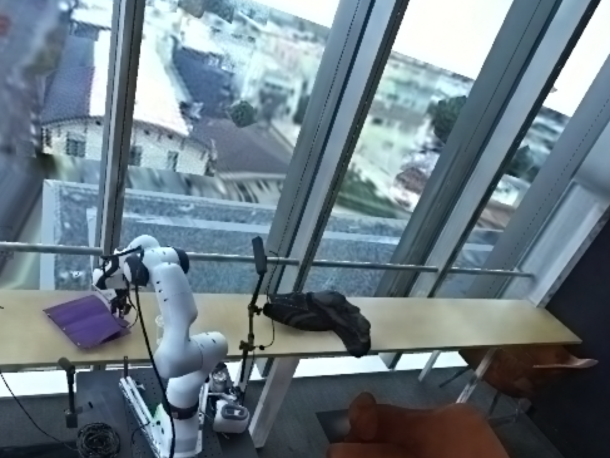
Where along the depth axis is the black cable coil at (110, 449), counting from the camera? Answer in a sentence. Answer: The distance from the camera to the black cable coil at (110, 449) is 1.48m.
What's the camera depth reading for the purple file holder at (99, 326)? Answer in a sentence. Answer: The camera sees the purple file holder at (99, 326) at a depth of 1.99m.
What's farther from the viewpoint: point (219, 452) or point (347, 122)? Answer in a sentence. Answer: Of point (219, 452) and point (347, 122), the camera is farther from point (347, 122).
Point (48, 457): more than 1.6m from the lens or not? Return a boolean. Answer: True
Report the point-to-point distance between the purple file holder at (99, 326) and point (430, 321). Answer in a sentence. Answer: The distance from the purple file holder at (99, 326) to point (430, 321) is 1.88m.
